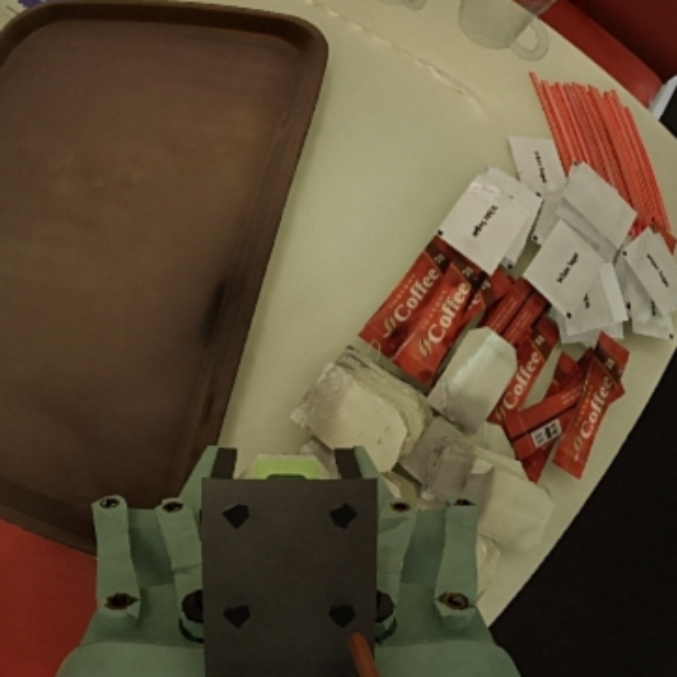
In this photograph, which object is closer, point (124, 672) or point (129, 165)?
point (124, 672)

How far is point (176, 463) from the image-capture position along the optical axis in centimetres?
28.0

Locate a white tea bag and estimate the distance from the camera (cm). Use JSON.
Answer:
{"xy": [353, 407], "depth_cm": 26.3}

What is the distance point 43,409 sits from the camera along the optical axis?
27.8cm

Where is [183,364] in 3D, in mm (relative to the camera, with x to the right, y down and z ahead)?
(-95, 16, 295)

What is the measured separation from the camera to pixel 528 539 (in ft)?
0.855

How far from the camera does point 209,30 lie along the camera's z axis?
0.351 m

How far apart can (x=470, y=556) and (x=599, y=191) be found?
0.307 meters

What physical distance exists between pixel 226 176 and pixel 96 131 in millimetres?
114

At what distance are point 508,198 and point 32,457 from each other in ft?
1.161

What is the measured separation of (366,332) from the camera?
0.312 meters

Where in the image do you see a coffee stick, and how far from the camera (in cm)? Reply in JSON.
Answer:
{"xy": [538, 424], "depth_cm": 29.2}

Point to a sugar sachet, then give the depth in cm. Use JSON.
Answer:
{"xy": [670, 278], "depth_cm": 31.5}

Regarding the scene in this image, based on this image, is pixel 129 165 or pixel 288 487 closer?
pixel 288 487

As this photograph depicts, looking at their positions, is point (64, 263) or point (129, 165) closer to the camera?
point (64, 263)

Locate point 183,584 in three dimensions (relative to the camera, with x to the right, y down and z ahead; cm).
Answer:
(-3.4, 5.5, 9.8)

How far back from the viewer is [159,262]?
1.007 ft

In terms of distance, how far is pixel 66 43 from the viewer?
0.340m

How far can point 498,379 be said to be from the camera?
11.42 inches

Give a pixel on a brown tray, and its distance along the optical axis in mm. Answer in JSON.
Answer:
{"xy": [53, 293], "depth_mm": 294}

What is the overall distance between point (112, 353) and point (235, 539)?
0.839 ft
